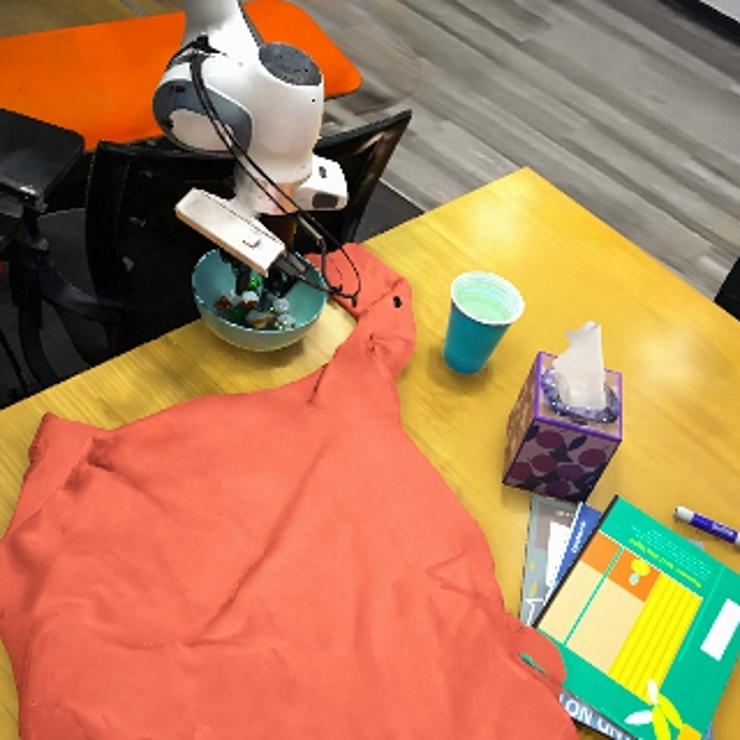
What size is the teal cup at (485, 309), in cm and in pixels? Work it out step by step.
Physical size ~ 13.6 cm
Endpoints: (476, 374), (490, 273)
Size in pixels = sqrt((490 - 476)**2 + (374 - 273)**2) = 102 px
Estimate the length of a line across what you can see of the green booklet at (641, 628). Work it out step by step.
Physical size ~ 20.7 cm
Endpoints: (562, 577), (725, 682)
Size in pixels = sqrt((725 - 562)**2 + (682 - 577)**2) = 194 px
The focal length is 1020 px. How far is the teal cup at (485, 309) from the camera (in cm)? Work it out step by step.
Depth = focal length * physical size / size in pixels = 1020 * 13.6 / 102 = 136.0 cm
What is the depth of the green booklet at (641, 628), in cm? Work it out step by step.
Depth = focal length * physical size / size in pixels = 1020 * 20.7 / 194 = 108.8 cm
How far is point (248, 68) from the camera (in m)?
1.052
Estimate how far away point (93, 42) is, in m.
2.385
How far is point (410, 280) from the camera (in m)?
1.472
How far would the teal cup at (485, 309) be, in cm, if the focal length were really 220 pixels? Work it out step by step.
Depth = focal length * physical size / size in pixels = 220 * 13.6 / 102 = 29.3 cm
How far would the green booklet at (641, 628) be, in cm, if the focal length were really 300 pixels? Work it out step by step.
Depth = focal length * physical size / size in pixels = 300 * 20.7 / 194 = 32.0 cm
